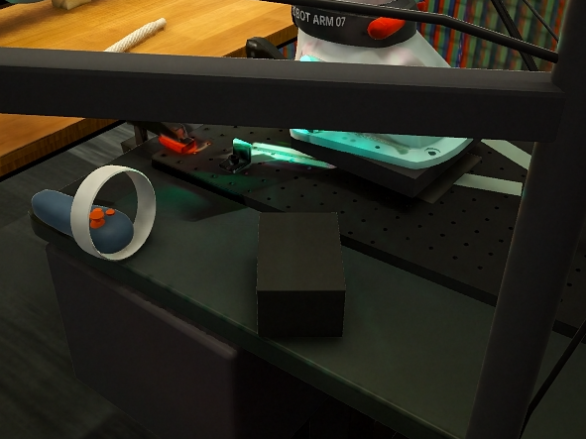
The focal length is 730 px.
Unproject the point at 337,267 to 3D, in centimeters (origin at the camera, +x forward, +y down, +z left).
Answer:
(61.8, 4.0, -3.8)

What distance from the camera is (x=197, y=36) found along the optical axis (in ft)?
3.83

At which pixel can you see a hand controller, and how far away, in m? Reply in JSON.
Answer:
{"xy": [113, 231], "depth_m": 0.697}

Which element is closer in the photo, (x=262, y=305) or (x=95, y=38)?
(x=262, y=305)

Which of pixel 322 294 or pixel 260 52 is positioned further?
pixel 260 52

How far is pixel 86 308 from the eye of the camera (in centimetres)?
77.3

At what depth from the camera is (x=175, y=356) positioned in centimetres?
70.2

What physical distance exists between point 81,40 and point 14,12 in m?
0.19

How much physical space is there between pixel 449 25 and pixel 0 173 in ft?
2.24

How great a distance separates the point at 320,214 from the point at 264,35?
58.0 cm

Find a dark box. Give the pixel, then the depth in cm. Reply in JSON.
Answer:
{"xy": [291, 304], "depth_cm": 60.2}

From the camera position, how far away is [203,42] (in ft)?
3.77

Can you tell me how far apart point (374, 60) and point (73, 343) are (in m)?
0.46

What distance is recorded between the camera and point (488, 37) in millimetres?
331

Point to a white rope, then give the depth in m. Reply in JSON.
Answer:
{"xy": [148, 32], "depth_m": 1.154}

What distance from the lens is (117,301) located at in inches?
28.43

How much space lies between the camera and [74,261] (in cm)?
74.7

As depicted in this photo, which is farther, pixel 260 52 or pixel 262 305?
pixel 260 52

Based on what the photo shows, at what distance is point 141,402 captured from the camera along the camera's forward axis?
801 millimetres

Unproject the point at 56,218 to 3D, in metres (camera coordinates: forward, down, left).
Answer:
(0.725, -0.001, 0.236)
